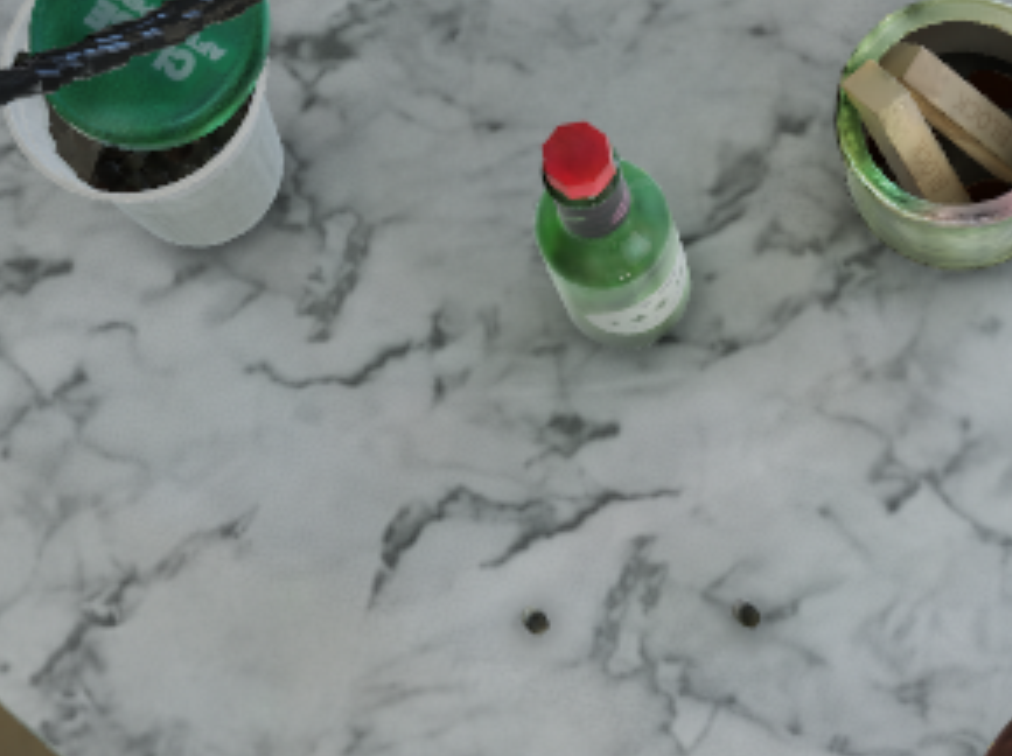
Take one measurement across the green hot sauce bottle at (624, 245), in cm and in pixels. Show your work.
True size ≈ 4.7 cm
Edge pixels: (550, 273), (675, 227)
Apparent size = √((675 - 550)² + (273 - 227)²) = 133 px
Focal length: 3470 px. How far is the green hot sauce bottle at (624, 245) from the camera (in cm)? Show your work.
Distance = focal length · true size / apparent size = 3470 · 4.7 / 133 = 122.6 cm
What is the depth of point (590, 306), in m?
1.244
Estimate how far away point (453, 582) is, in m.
1.291
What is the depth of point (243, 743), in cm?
128.5
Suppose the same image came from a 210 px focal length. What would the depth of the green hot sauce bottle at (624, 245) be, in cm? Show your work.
Distance = focal length · true size / apparent size = 210 · 4.7 / 133 = 7.4 cm
